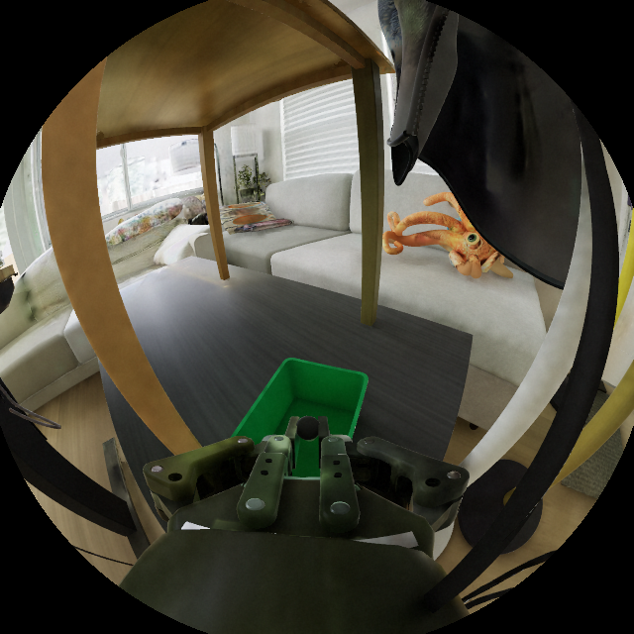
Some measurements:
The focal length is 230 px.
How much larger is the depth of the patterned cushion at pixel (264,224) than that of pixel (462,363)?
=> roughly 1.053 m
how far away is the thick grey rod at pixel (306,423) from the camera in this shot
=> roughly 0.133 m
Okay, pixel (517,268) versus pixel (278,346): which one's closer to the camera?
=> pixel (278,346)
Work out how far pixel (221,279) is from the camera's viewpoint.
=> roughly 0.733 m
